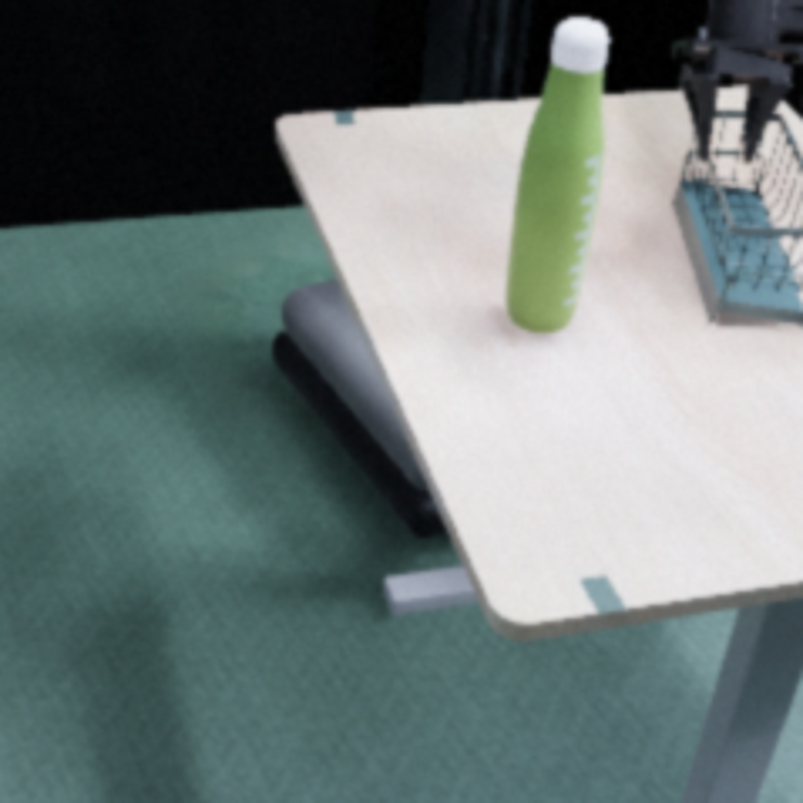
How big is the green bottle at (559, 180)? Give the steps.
True size ≈ 23.2 cm
Edge pixels: (538, 331), (575, 70)
Size in pixels = √((575 - 538)² + (331 - 70)²) = 264 px
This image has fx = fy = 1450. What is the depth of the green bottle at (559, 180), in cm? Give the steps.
Depth = focal length · true size / size in pixels = 1450 · 23.2 / 264 = 127.4 cm
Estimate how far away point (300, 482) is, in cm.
217.7
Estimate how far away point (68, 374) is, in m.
2.345
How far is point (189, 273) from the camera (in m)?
2.598
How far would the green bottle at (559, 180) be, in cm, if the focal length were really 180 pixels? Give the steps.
Depth = focal length · true size / size in pixels = 180 · 23.2 / 264 = 15.8 cm
